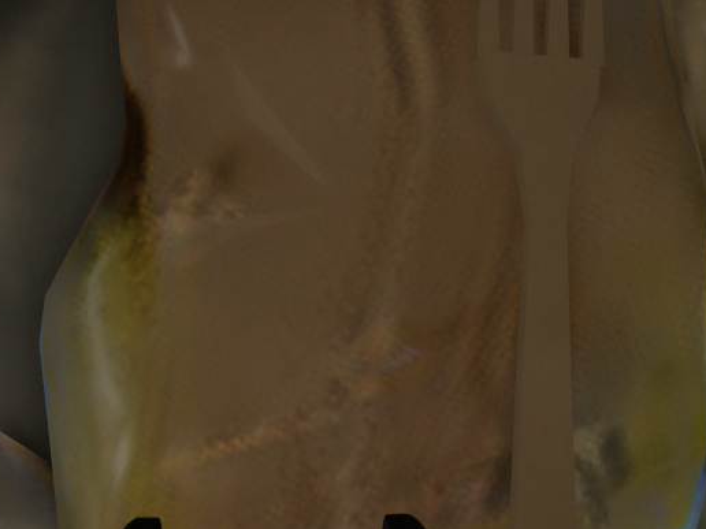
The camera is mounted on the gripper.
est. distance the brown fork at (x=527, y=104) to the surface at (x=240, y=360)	6.5 cm
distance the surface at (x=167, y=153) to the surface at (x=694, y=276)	9.3 cm
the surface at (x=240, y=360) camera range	16.3 cm
